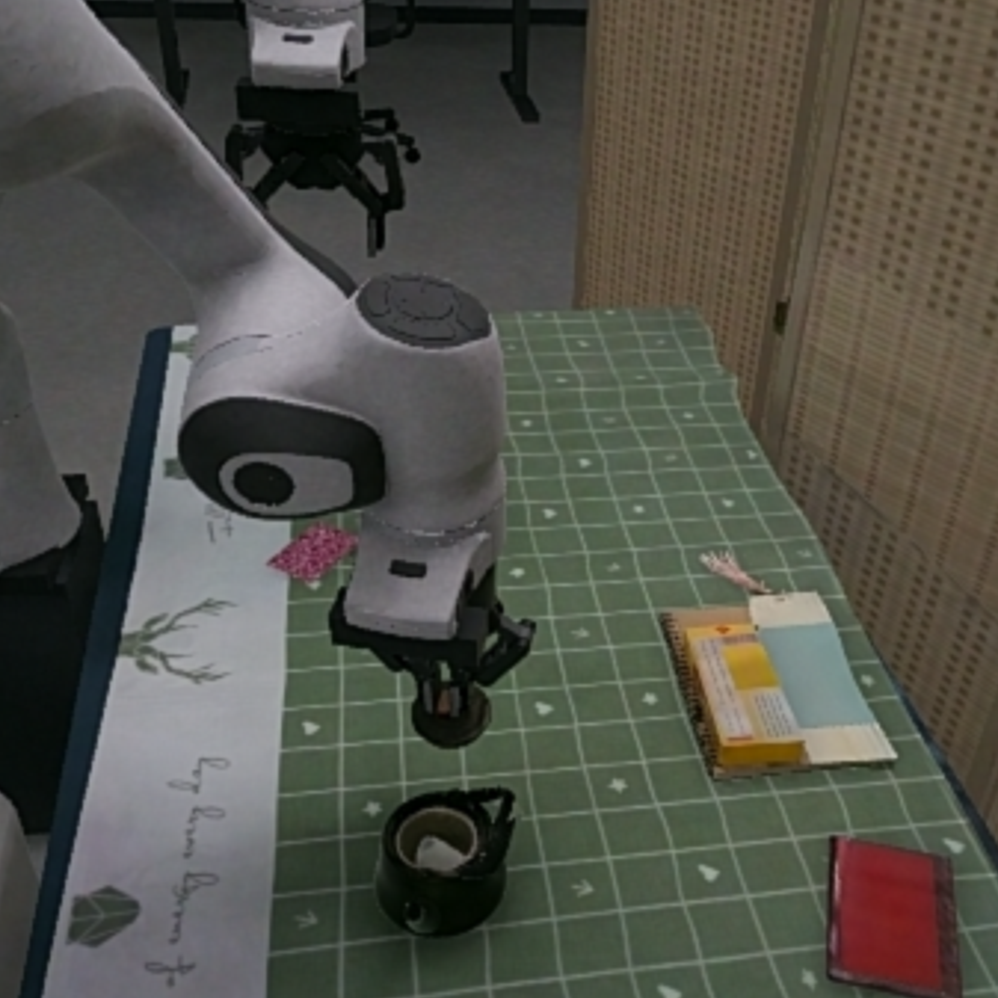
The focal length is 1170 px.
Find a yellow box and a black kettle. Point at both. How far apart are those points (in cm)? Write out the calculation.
Yellow box: pixel (744, 727), depth ≈ 95.6 cm
Black kettle: pixel (404, 898), depth ≈ 79.5 cm
Offset across the image ≈ 26.5 cm
Depth offset = 95.6 − 79.5 = 16.1 cm
Total distance = √(offset across the image² + depth offset²) = √(26.5² + 16.1²) = 31.0 cm
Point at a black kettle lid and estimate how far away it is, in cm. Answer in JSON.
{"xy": [460, 727], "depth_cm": 85.0}
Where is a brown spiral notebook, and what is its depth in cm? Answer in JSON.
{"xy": [679, 617], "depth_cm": 110.2}
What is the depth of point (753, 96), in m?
1.80
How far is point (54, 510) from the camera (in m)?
1.11
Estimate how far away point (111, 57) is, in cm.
52.6
